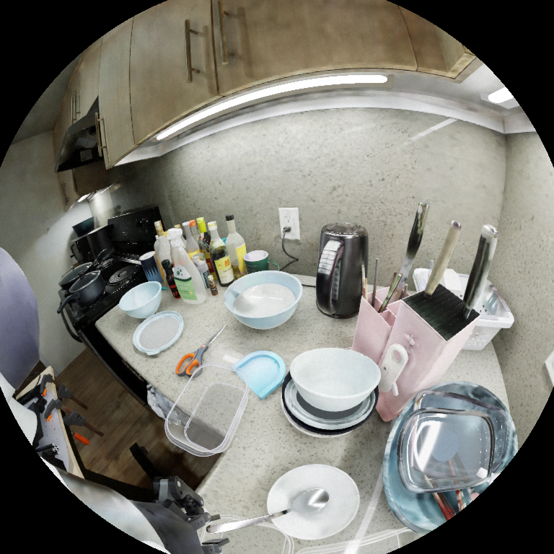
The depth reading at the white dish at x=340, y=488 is 17.9 cm.
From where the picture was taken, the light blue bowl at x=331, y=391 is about 31.3 cm away.
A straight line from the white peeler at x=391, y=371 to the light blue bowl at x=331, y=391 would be 11.0 cm long.
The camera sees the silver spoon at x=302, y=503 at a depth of 17.3 cm.
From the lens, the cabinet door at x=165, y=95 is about 31.7 cm away.
